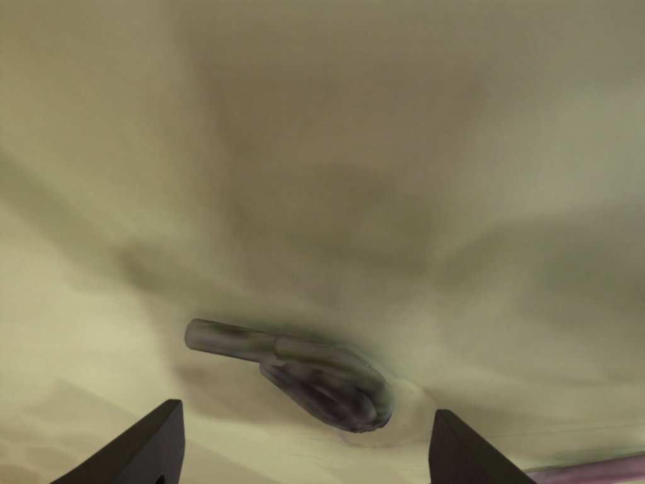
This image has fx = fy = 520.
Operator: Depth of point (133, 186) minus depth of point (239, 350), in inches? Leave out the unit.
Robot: -0.9
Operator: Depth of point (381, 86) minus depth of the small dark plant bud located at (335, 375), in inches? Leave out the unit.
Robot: -1.8
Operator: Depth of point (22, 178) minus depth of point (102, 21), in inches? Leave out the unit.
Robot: 0.9
